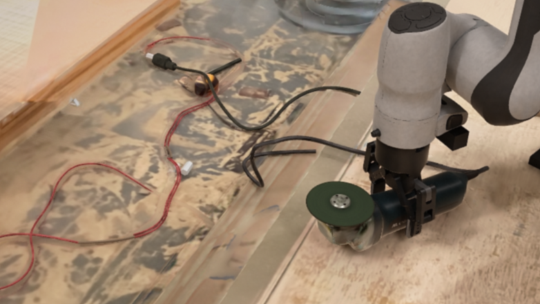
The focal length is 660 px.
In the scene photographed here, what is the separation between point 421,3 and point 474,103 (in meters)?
0.14

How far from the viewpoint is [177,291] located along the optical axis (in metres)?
1.12

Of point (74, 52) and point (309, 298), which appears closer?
point (309, 298)

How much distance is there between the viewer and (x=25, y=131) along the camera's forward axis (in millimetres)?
1585

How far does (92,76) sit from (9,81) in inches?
8.75

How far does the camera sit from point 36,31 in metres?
1.85

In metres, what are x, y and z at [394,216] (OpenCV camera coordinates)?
(0.184, 0.095, 0.971)

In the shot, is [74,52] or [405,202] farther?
[74,52]

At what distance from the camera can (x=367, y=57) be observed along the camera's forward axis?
1.74 m

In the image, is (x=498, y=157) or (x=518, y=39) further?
(x=498, y=157)

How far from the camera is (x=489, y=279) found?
93.5 cm

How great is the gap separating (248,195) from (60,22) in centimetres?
92.0

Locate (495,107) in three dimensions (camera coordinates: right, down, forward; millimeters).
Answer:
(270, -53, 791)

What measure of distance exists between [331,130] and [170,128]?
15.54 inches

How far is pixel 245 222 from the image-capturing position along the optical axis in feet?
4.11

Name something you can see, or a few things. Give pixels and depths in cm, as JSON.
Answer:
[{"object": "dark angle grinder", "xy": [337, 206], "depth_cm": 92.3}, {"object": "black cord", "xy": [254, 167], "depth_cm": 124.9}]

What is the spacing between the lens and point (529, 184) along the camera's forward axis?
1.10m

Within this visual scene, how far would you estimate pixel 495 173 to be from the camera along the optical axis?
1.12 meters
